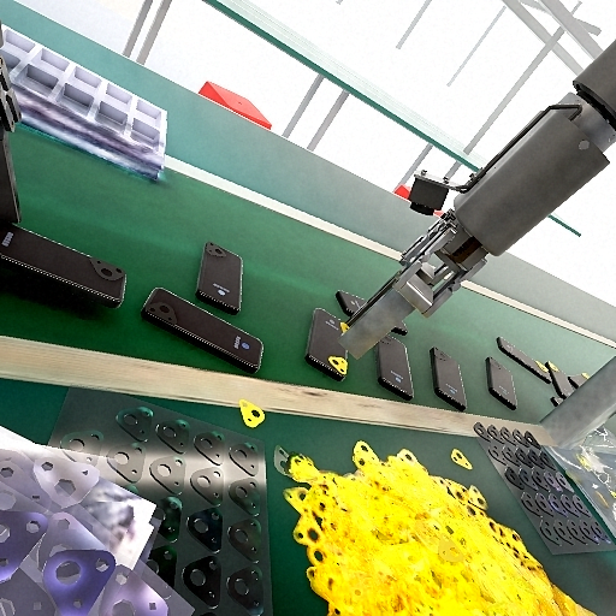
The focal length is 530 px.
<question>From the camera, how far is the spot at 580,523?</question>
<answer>about 59.9 cm</answer>
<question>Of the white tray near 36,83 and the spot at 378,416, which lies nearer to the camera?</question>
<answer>the spot at 378,416</answer>
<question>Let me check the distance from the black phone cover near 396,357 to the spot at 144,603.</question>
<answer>about 47.5 cm</answer>
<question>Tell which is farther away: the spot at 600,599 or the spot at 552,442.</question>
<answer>the spot at 552,442</answer>
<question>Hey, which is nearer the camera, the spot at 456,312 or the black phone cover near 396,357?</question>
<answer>the black phone cover near 396,357</answer>
